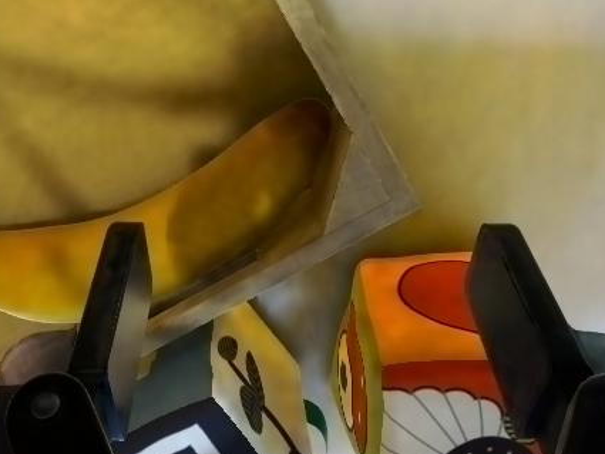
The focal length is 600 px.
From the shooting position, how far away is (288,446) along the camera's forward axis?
0.250 m

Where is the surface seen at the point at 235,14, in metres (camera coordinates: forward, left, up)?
(0.233, 0.027, 0.085)

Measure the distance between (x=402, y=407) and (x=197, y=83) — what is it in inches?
5.81

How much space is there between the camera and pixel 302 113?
0.766ft

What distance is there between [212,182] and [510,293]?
13.8cm

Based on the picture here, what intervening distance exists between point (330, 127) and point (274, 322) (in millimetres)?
109

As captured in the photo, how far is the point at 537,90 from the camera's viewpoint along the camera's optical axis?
0.262 m

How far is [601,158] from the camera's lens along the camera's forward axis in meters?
0.278

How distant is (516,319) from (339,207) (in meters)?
0.109

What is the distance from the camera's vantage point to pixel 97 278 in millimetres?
109

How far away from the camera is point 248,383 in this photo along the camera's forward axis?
24.8 centimetres

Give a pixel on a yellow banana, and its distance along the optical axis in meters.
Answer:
(202, 239), 0.231 meters

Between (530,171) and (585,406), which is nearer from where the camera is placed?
(585,406)

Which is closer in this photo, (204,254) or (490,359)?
(490,359)

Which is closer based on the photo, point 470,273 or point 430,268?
point 470,273

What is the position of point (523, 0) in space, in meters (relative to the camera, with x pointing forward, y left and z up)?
(0.245, -0.089, 0.092)

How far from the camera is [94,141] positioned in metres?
0.250

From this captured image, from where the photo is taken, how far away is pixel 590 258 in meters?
0.299
